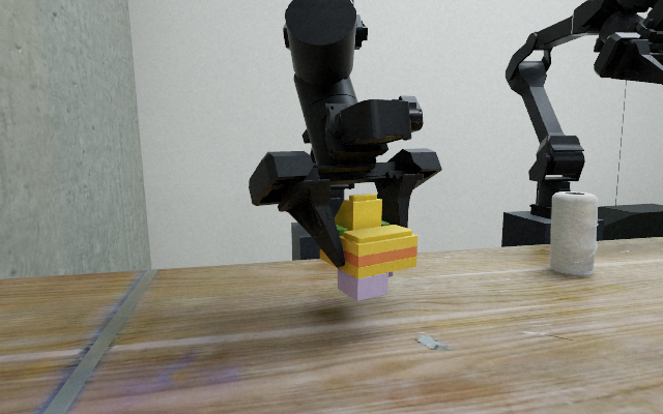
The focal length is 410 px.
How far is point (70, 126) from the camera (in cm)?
82.8
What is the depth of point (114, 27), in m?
1.124
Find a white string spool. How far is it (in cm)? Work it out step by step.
Position in the image: (572, 228)
Edge pixels: (573, 191), (573, 275)
Span in the image = 275 - 191 = 84 px
True span ≈ 10.6 cm
Distance = focal length × true span / span in the image = 410 × 10.6 / 84 = 51.7 cm
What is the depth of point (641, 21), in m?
0.637
